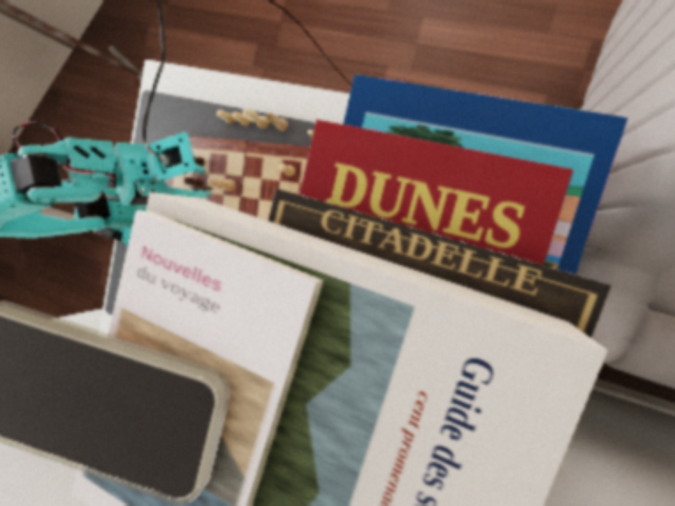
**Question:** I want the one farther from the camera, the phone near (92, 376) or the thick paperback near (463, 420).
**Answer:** phone

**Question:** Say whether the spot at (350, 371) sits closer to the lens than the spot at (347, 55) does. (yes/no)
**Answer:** Yes.

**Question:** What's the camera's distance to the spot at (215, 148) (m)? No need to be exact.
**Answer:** 0.53

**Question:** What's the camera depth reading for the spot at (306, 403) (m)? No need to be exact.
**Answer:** 0.17

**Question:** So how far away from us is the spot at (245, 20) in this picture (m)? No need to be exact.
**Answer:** 1.37

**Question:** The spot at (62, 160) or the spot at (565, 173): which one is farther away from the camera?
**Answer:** spot at (62, 160)

